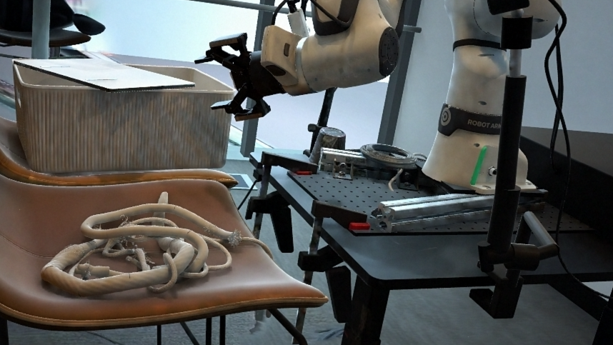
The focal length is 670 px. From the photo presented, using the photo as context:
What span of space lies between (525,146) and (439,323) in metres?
1.113

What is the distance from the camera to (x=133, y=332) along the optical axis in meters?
2.052

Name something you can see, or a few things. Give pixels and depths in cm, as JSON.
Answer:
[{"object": "white board lid", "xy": [92, 77], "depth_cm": 119.8}, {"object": "frayed white cord", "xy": [168, 259], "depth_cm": 81.5}, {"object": "white rope", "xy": [194, 265], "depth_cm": 87.9}, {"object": "long white cord", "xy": [210, 240], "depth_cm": 95.3}]

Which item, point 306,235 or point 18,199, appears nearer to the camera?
point 18,199

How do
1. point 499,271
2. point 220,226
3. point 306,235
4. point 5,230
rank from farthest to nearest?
1. point 306,235
2. point 220,226
3. point 499,271
4. point 5,230

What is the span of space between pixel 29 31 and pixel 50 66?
5.598 ft

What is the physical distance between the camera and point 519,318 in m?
2.572

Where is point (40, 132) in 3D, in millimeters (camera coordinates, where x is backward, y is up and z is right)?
(-1136, 68, -452)

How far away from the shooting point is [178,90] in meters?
1.219

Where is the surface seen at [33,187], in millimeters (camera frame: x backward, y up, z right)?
(-1063, -24, -434)

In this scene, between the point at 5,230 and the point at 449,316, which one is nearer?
the point at 5,230

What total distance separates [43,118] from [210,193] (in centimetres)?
30.7

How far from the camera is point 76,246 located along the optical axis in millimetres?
907

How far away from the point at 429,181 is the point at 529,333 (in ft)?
4.397

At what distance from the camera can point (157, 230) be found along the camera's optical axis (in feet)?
3.016

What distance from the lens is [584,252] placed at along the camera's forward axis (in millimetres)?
1178

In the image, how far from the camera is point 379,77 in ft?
3.241

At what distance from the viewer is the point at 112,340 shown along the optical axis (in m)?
1.994
